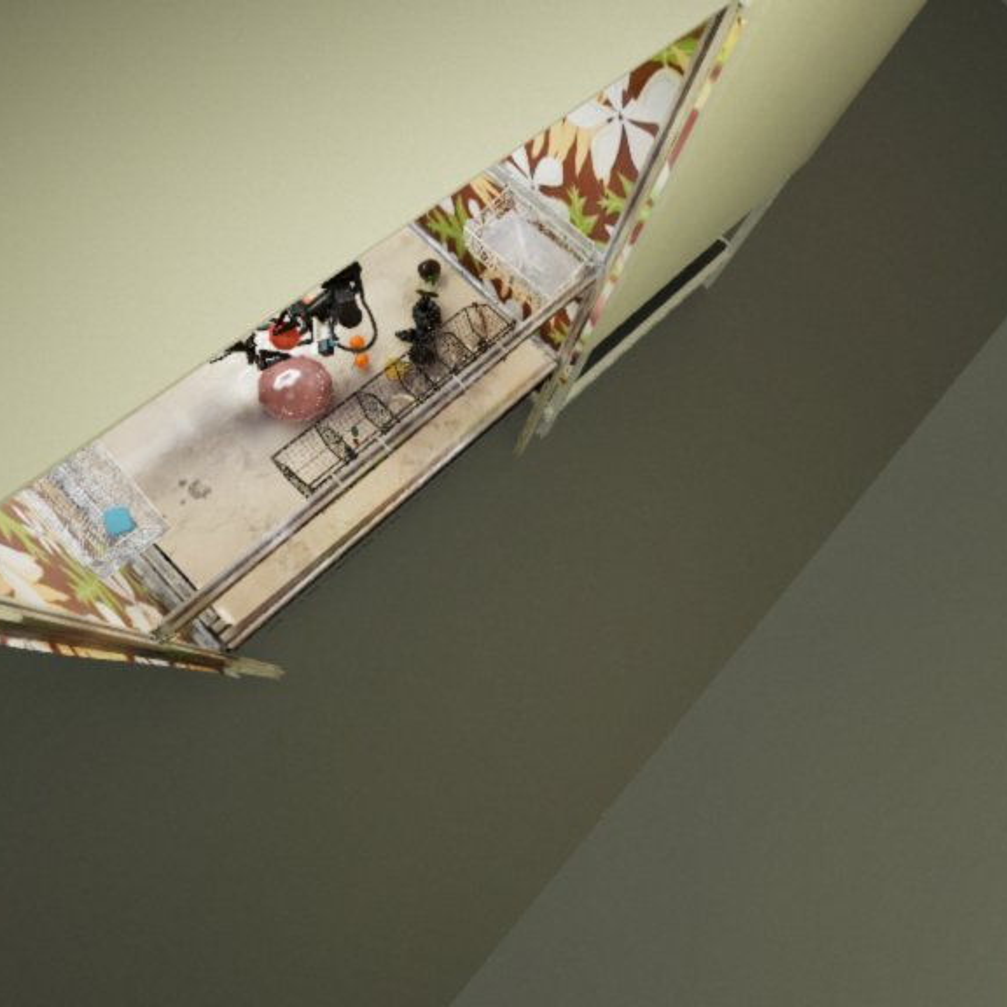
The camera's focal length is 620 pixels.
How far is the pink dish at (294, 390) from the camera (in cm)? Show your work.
True size ≈ 18.7 cm
Edge pixels: (264, 405), (328, 373)
Size in the image = sqrt((328 - 264)^2 + (405 - 373)^2) = 72 px
Distance = focal length * true size / size in the image = 620 * 18.7 / 72 = 161.0 cm
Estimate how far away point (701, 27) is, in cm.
93.2
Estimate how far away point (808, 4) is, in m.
1.054
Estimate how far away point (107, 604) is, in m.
1.076
